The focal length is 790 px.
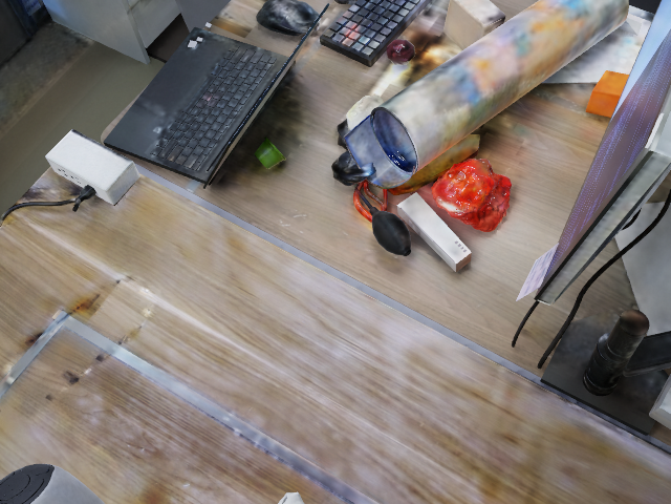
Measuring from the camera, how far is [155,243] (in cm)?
126.7

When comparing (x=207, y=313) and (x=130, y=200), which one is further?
(x=130, y=200)

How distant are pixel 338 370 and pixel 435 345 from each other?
0.15 m

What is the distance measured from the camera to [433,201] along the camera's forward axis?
4.319 ft

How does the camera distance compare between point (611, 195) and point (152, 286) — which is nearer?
point (611, 195)

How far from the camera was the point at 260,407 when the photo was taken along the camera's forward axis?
44.08 inches

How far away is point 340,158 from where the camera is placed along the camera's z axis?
1.33 metres

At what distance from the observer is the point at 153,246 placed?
1.26 m

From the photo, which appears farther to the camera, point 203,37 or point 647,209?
point 203,37

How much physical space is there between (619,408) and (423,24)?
0.80 m

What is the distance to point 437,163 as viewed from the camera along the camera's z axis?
133.3 centimetres

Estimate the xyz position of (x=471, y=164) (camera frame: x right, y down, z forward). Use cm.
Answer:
(21.9, -14.1, 126.8)

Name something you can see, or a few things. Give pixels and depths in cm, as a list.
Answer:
- white power socket box (109, 167): 128.9 cm
- black laptop (179, 113): 143.6 cm
- white small box (425, 214): 126.8 cm
- large mottled tube (537, 37): 130.8 cm

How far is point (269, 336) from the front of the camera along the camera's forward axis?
1.17 meters

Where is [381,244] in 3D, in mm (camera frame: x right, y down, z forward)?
(72, -13, 1251)

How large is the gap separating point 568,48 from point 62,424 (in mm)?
1011

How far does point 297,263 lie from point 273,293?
63 millimetres

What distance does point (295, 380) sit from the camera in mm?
1135
